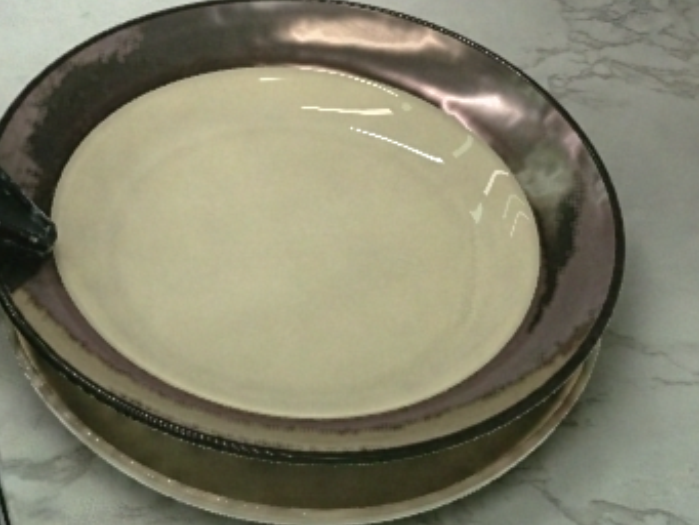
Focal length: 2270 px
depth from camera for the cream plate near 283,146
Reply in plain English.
It's roughly 84.4 cm from the lens.
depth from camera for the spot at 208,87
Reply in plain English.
It's roughly 84.8 cm from the lens.
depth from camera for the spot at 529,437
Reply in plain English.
It's roughly 75.8 cm from the lens.
